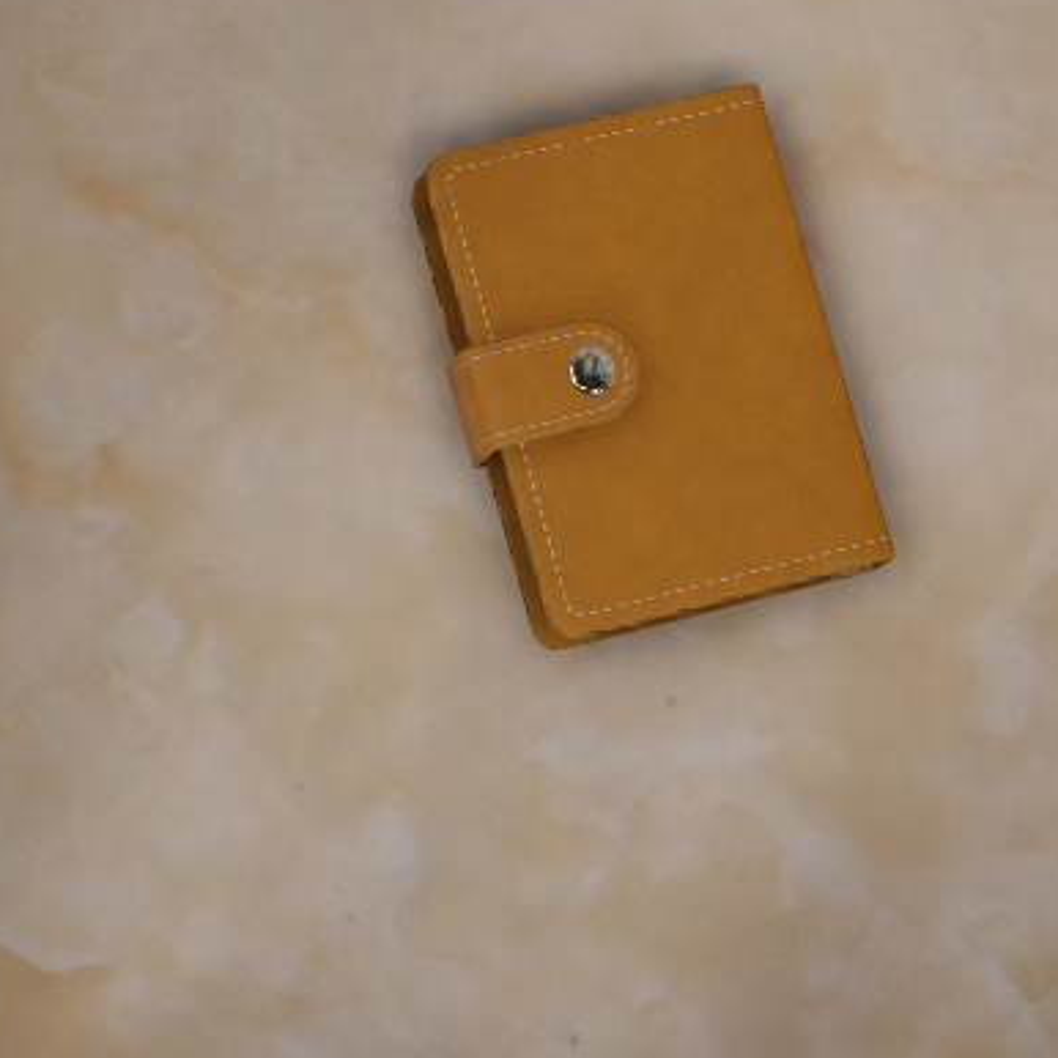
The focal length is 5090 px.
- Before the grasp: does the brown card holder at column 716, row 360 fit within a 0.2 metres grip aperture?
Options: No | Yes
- Yes
